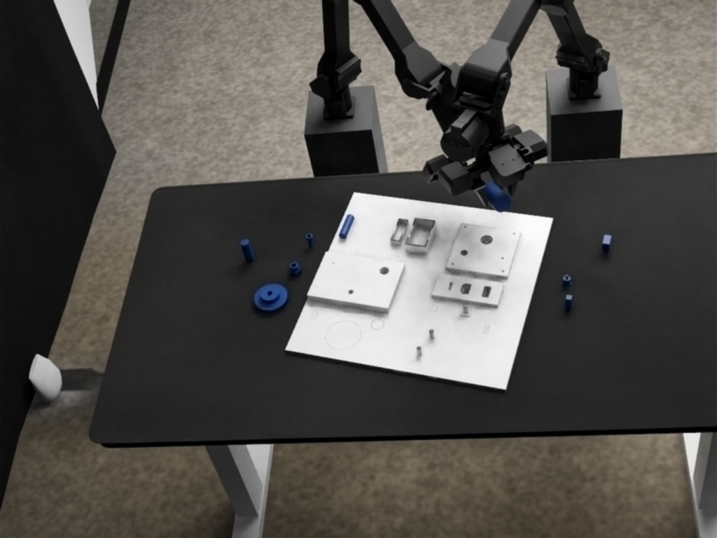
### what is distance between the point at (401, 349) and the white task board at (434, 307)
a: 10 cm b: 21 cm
a: 10 cm

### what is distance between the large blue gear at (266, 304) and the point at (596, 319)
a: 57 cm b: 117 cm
a: 57 cm

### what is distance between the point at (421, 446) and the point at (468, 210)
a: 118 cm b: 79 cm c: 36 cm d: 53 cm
b: 79 cm

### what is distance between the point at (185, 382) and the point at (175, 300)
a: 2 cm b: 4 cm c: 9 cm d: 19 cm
d: 19 cm

